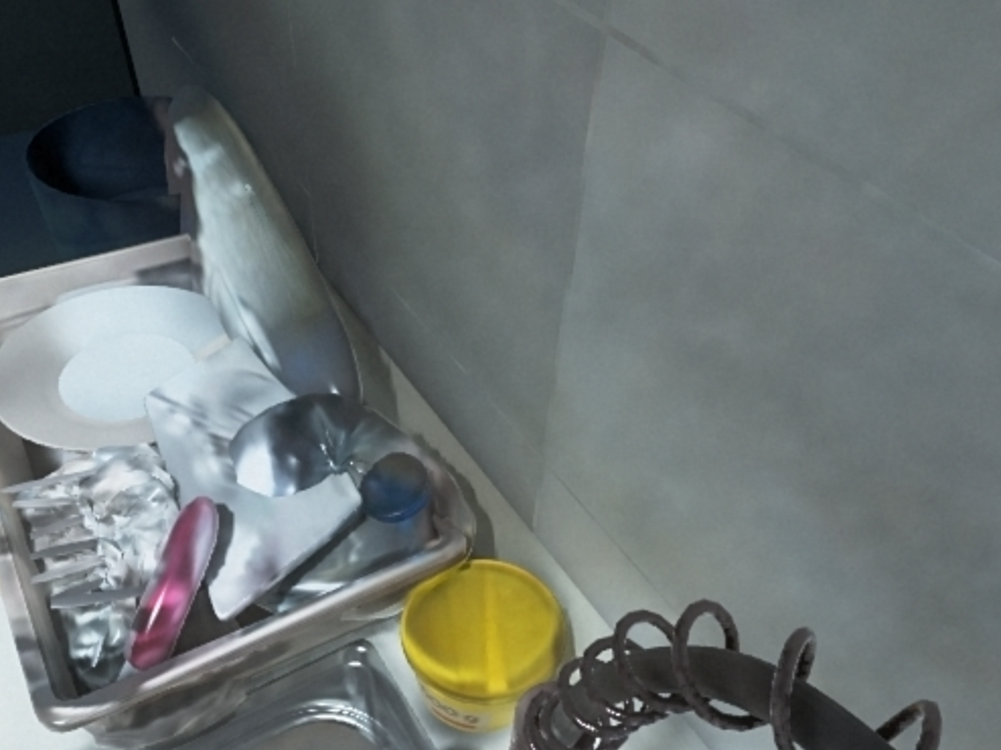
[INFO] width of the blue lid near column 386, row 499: 5.8 cm
